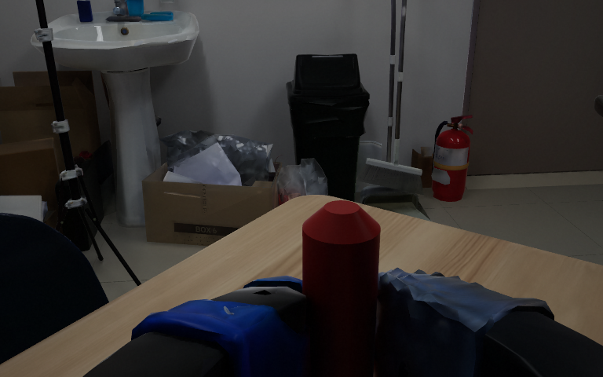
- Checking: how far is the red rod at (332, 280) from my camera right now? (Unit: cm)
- 5.8 cm
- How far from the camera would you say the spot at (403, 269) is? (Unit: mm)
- 536 mm
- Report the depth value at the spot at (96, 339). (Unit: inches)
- 17.3 in
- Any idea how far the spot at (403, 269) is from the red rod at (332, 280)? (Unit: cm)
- 49.1 cm
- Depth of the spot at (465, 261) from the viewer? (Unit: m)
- 0.549 m
